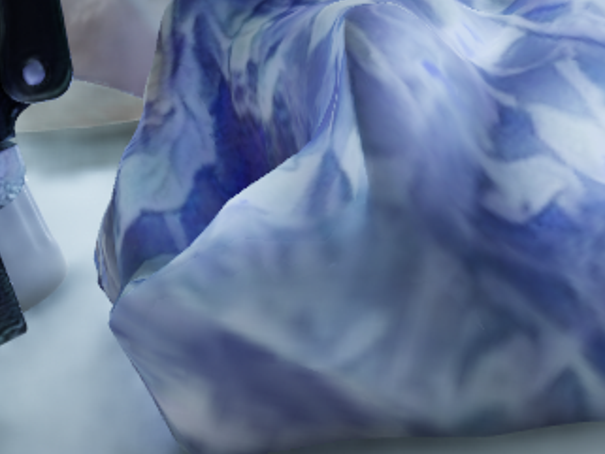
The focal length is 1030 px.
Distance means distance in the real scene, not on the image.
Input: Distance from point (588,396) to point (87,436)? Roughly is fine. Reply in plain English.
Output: My estimate is 9 cm.
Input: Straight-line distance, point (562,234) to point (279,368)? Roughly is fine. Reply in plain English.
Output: Best guess: 5 cm.
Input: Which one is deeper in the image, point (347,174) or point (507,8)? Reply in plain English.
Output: Probably point (507,8).
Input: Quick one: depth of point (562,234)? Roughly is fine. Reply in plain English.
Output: The camera is 16 cm from point (562,234).
